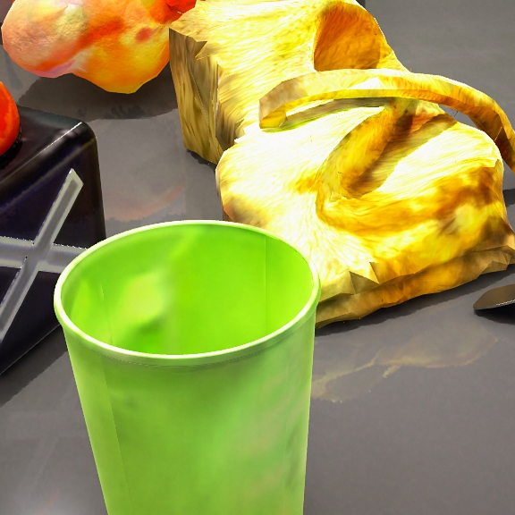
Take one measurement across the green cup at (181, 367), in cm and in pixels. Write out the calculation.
Actual size ~ 7.8 cm
Endpoints: (72, 367), (312, 367)
Size in pixels = 312 - 72 = 240 px
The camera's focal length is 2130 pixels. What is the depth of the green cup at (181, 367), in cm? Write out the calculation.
Depth = focal length * actual size / size in pixels = 2130 * 7.8 / 240 = 69.2 cm
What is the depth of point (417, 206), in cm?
89.0
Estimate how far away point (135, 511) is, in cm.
71.4
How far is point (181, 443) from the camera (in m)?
0.688
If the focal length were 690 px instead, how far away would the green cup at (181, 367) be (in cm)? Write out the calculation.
Depth = focal length * actual size / size in pixels = 690 * 7.8 / 240 = 22.4 cm
